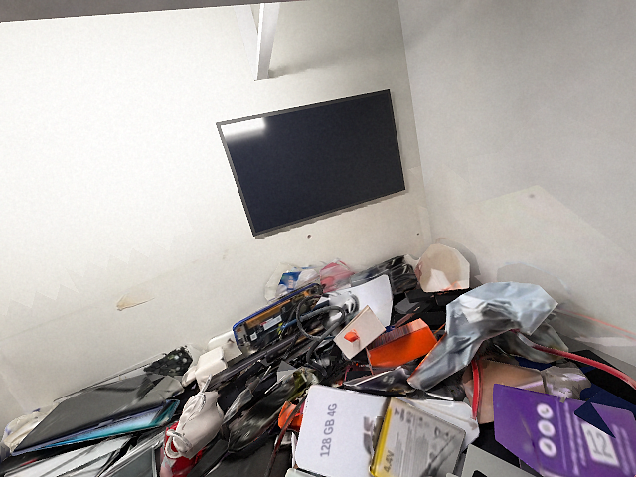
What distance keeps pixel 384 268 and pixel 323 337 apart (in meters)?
0.20

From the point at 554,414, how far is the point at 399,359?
12.8 cm

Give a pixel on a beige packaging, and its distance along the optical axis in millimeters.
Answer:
(450,265), 394 millimeters

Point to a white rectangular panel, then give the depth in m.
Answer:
[323, 453], 0.215 m

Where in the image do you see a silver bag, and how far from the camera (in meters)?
(510,306), 0.255 meters

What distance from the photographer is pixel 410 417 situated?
8.87 inches

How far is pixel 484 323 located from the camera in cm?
24.9

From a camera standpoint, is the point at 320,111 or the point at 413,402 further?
the point at 320,111

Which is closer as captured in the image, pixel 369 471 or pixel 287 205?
pixel 369 471

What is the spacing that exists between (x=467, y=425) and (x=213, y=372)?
0.31 meters

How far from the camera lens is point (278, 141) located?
15.03 inches

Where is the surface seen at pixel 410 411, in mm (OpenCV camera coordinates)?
(90, 168, 229)

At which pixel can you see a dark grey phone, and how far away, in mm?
(89, 406), 328 mm

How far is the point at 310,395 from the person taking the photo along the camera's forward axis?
258mm

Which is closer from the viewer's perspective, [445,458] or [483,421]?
[445,458]

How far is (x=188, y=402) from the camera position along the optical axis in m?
0.28

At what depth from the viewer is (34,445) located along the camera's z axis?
28.3 centimetres

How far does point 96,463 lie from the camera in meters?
0.28

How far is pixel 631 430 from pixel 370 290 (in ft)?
0.89

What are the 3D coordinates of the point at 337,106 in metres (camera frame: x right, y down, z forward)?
(0.033, -0.221, 0.399)

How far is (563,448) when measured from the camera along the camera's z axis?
174mm
